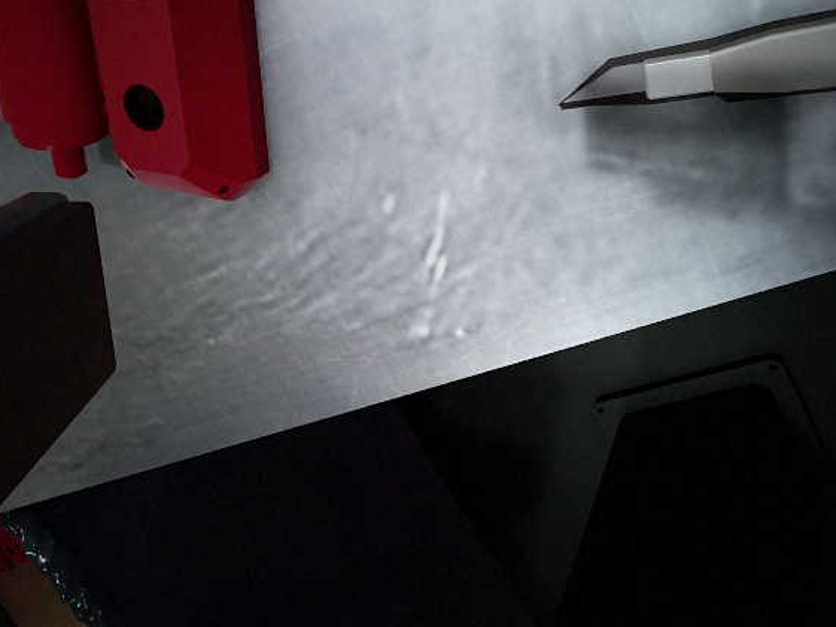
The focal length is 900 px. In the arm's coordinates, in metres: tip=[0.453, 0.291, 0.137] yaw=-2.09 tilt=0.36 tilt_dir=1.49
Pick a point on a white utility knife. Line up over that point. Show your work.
White utility knife: at (830, 36)
Spot straight below the gripper: (637, 44)
Offset right in the image: about 0.037 m
Offset up in the image: about 0.006 m
Image right, in the arm's axes = (cos(yaw), sin(yaw)) = (cos(-2.09), sin(-2.09)) = (-0.496, -0.868)
Image up, in the arm's axes = (-sin(yaw), cos(yaw)) = (0.868, -0.496)
Move = offset right * image right + offset up * image up = 0.037 * (-0.496, -0.868) + 0.006 * (0.868, -0.496) = (-0.013, -0.035) m
Target = tip + move = (0.453, 0.291) + (-0.013, -0.035) = (0.440, 0.256) m
Distance to move = sqrt((-0.013)^2 + (-0.035)^2) = 0.037 m
Lined up before the move (within 0.02 m)? 0.037 >= 0.02, so no
